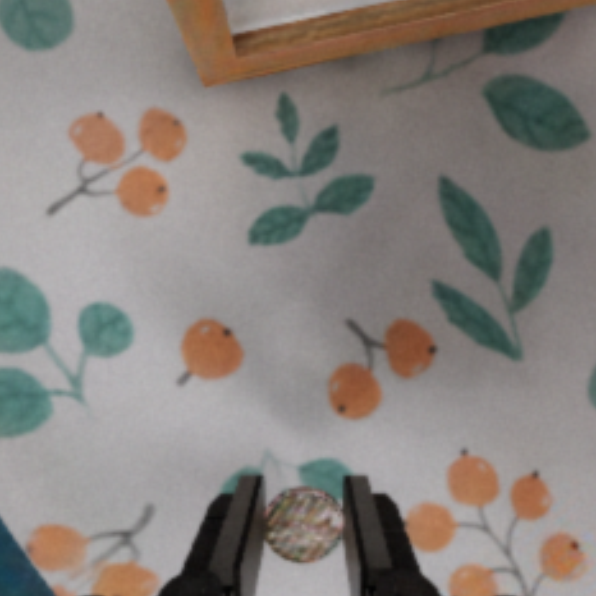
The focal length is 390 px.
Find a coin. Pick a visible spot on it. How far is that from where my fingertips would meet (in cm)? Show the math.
Where the fingertips would meet: at (303, 518), depth ≈ 11.1 cm
Coin: at (315, 538), depth ≈ 11.8 cm
Ahead = object depth − fingertip depth = 11.8 − 11.1 = 0.7 cm
Right of the fingertips ≈ 0.4 cm
Down from the fingertips ≈ 1.0 cm
Straight-line distance = √(ahead² + right² + down²) = √(0.7² + 0.4² + 1.0²) = 1.3 cm
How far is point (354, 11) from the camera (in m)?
0.148
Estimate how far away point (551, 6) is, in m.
0.158
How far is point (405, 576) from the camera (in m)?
0.076
